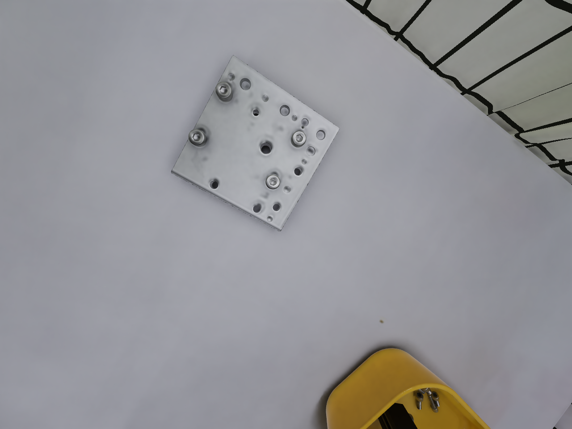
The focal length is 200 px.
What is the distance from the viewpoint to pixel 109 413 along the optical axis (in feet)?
0.777

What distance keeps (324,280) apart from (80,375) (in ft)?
1.001

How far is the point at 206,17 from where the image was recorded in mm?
193

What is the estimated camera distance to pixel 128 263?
0.708ft

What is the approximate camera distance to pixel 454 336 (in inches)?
11.11

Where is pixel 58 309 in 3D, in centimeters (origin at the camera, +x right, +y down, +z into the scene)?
(-24.9, 10.4, 21.4)

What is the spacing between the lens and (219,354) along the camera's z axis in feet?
0.797

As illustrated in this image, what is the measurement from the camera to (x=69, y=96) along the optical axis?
0.188 meters

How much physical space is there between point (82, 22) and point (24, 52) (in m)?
0.060

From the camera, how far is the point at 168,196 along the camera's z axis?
0.693 ft

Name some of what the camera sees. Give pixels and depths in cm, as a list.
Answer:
- silver metal mounting board [226, 158]: 18.0 cm

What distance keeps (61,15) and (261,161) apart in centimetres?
22.6

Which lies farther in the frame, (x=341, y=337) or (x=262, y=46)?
(x=341, y=337)

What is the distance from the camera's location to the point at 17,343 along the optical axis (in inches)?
8.41

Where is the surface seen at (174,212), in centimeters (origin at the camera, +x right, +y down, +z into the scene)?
(-12.2, -0.3, 21.4)

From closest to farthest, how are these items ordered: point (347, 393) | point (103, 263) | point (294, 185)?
1. point (294, 185)
2. point (103, 263)
3. point (347, 393)

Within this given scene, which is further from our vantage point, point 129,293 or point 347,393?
point 347,393

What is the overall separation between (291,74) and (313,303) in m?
0.268
